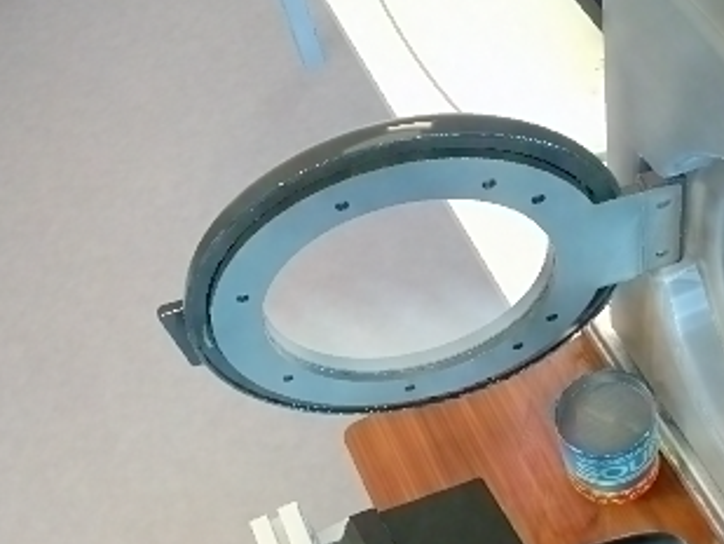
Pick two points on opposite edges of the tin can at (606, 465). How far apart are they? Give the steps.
Real span ≈ 5.9 cm
Edges: (567, 472), (658, 458)
Span in the image = √((658 − 567)² + (472 − 458)²) = 92 px
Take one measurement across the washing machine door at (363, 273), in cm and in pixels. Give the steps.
Real span ≈ 27.3 cm
Edges: (161, 324), (644, 204)
Span in the image = √((644 − 161)² + (324 − 204)²) = 498 px
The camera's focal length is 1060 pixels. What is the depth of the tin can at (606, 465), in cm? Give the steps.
Depth = focal length × real span ÷ span in the image = 1060 × 5.9 ÷ 92 = 68.0 cm
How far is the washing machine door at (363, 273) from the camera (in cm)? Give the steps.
Depth = focal length × real span ÷ span in the image = 1060 × 27.3 ÷ 498 = 58.1 cm
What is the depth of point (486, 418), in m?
0.80
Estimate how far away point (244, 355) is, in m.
0.63
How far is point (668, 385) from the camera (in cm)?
68.6
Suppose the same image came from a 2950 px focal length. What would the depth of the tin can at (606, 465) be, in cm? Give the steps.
Depth = focal length × real span ÷ span in the image = 2950 × 5.9 ÷ 92 = 189.2 cm
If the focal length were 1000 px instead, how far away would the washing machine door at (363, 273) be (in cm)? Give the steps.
Depth = focal length × real span ÷ span in the image = 1000 × 27.3 ÷ 498 = 54.8 cm
